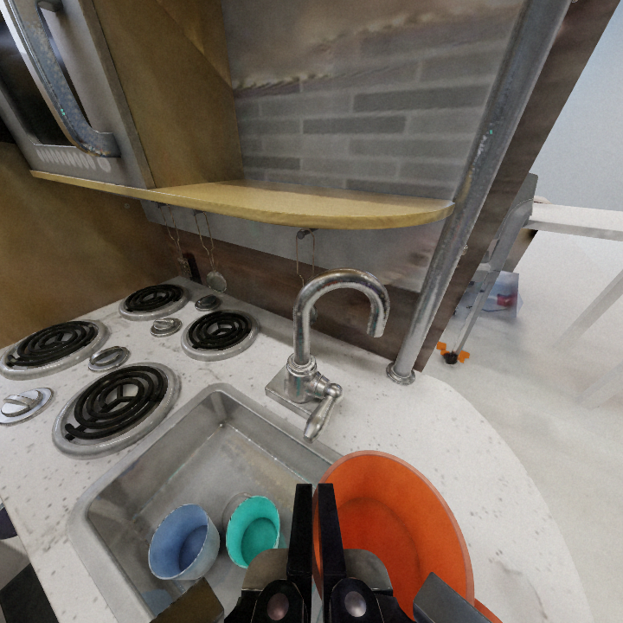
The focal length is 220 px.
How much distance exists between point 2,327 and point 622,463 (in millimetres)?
1704

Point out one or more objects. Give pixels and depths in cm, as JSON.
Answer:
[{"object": "hanging skimmer", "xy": [215, 284], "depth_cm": 42.5}, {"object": "tap lever", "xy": [311, 431], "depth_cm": 22.6}, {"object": "teal cup", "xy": [247, 536], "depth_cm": 24.2}, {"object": "faucet", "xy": [305, 315], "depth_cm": 22.0}, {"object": "blue cup", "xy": [179, 532], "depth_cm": 22.8}]

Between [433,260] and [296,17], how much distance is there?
25.4 centimetres

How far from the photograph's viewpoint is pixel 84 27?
163 millimetres

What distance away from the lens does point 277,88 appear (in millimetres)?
238

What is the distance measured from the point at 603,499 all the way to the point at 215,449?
115.9 centimetres

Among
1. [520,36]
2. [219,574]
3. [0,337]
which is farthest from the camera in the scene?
[0,337]

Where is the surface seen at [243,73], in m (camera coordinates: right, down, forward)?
(-0.075, -0.260, 0.248)

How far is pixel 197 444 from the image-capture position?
12.29 inches

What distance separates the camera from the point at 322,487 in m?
0.090

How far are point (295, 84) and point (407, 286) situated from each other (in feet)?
0.798

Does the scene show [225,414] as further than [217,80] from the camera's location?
Yes

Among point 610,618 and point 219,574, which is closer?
point 219,574

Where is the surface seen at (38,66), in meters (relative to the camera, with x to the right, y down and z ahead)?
(-0.195, -0.175, 0.162)

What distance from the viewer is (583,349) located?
47.88 inches

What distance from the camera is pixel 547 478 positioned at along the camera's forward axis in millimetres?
718

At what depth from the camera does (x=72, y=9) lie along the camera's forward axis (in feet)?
0.528

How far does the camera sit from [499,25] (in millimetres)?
152
